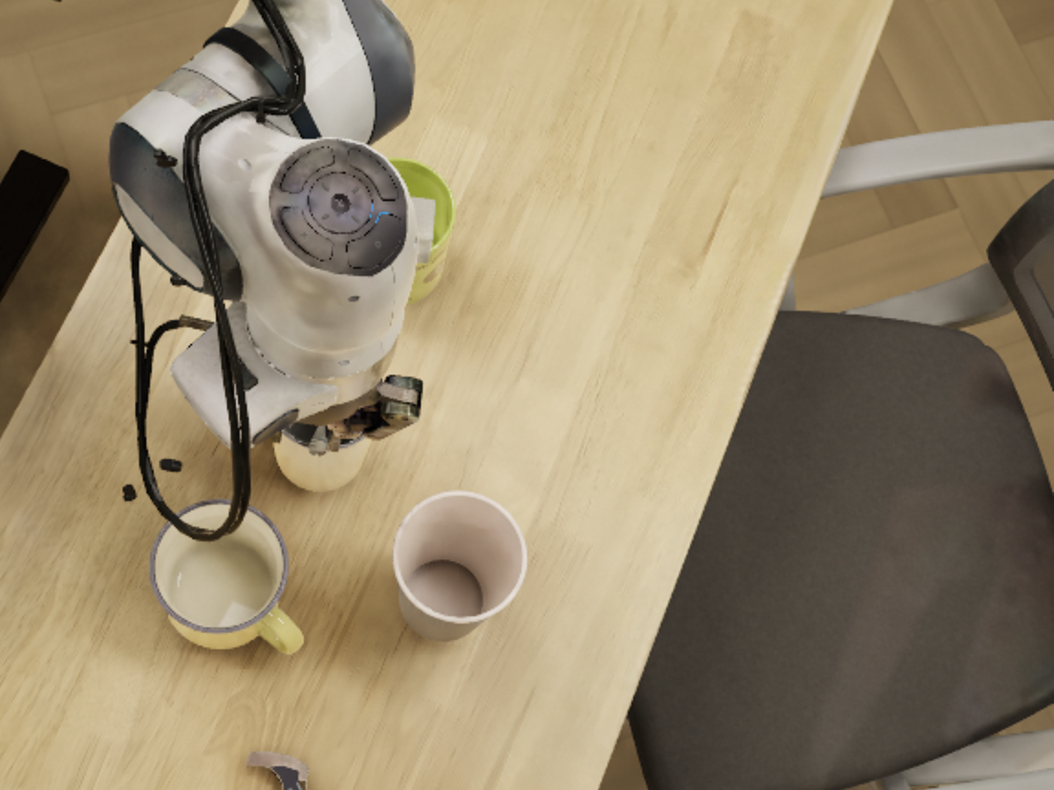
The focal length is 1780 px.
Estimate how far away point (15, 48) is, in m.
2.203
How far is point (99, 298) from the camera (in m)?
1.385
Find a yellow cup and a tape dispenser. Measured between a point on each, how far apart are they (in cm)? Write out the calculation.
Yellow cup: pixel (216, 591), depth: about 130.8 cm
Tape dispenser: pixel (290, 772), depth: about 126.0 cm
Difference across the image: about 13.7 cm
Depth difference = 130.8 - 126.0 = 4.8 cm
Distance = sqrt(difference across the image^2 + depth difference^2) = sqrt(13.7^2 + 4.8^2) = 14.5 cm
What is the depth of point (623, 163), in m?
1.475
